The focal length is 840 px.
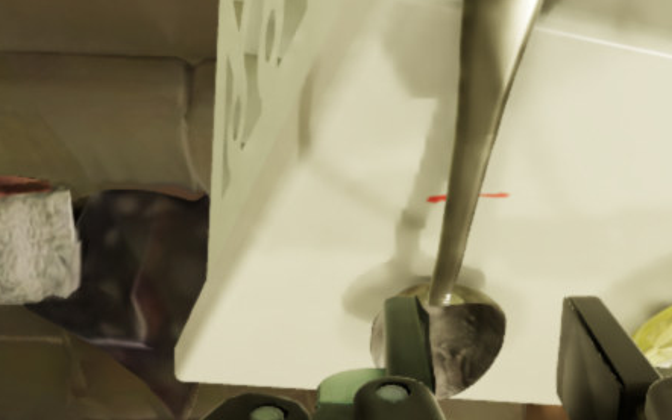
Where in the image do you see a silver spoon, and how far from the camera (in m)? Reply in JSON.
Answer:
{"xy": [504, 3], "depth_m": 0.136}

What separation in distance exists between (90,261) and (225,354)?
5.050 ft

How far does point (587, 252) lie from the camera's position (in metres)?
0.235

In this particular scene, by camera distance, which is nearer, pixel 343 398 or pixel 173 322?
pixel 343 398

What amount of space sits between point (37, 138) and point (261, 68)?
4.693ft

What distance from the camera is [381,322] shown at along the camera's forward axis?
25.9 cm

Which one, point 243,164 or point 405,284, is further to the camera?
point 243,164

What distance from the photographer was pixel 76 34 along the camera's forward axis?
1.602 metres

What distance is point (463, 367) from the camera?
10.97 inches

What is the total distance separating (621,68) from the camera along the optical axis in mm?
156

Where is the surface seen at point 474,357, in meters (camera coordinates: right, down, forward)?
(0.046, 0.049, 0.274)

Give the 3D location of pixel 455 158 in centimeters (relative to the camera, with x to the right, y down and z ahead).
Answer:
(2.4, -1.0, 17.0)

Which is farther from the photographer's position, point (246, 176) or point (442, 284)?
point (246, 176)

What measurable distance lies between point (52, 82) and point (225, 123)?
1.273m

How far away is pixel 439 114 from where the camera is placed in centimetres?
16.9

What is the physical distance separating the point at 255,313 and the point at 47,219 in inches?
62.52

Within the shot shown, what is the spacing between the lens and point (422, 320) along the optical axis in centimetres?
15.4

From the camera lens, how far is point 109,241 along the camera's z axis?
5.862 ft
